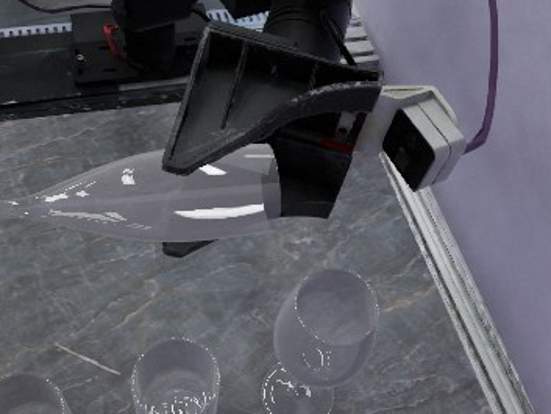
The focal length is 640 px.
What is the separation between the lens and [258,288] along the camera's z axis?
677mm

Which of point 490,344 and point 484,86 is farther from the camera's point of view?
point 490,344

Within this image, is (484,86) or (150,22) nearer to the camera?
(484,86)

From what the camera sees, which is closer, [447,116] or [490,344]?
[447,116]

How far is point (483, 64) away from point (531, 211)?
6.43 inches

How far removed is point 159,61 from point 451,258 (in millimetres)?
436

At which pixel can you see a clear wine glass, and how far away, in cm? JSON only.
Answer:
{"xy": [163, 214], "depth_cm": 33.7}

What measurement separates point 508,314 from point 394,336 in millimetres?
139

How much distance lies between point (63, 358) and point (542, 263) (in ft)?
1.55

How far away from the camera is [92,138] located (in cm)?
76.4

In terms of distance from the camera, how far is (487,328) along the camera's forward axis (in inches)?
29.26

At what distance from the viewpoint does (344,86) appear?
1.108 ft

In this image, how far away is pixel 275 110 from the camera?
0.33 m

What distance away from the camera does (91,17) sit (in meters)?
0.87

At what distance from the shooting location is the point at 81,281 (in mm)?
659

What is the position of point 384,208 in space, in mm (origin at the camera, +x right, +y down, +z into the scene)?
(129, 2, 755)

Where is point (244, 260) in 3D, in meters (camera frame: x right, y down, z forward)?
(-0.033, 0.057, 0.694)

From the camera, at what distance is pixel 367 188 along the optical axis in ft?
2.52
